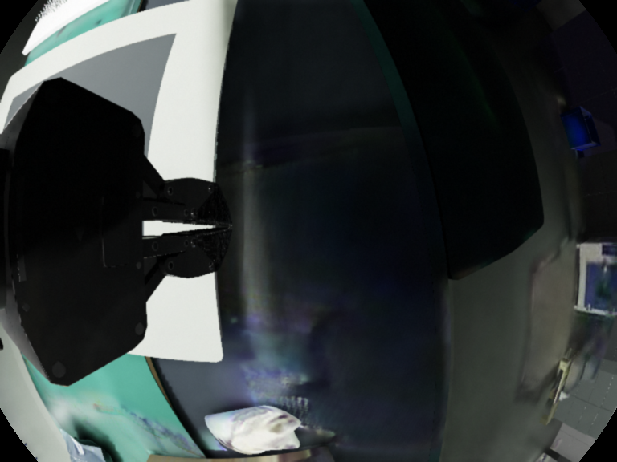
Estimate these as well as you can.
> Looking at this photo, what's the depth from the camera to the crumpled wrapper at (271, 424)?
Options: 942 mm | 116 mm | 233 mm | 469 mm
233 mm
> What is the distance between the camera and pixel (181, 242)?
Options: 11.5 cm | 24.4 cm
11.5 cm
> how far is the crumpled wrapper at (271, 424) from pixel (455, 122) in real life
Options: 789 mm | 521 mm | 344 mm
521 mm
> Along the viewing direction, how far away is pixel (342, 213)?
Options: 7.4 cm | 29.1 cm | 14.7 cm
29.1 cm
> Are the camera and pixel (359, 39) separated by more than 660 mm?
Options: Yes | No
No
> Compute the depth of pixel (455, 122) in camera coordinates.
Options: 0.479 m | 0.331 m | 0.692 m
0.331 m
